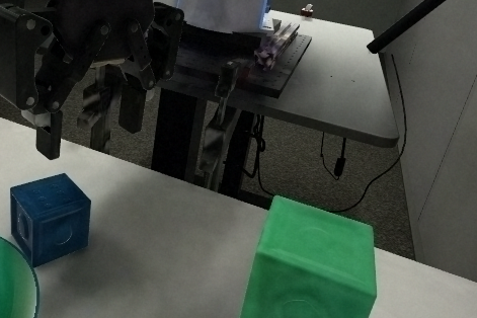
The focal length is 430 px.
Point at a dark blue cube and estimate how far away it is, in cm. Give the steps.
Position in the image: (53, 221)
Edges: (40, 179), (62, 257)
Size in the image = √((62 − 40)² + (257 − 179)²) = 81 px
Real size ≈ 7.4 cm
Distance from the camera = focal length × real size ÷ size in the image = 430 × 7.4 ÷ 81 = 39.3 cm
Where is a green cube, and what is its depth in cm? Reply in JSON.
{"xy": [304, 253], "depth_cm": 20.5}
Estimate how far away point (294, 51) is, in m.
0.800
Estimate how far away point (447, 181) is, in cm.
141.9
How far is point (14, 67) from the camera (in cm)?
24.5
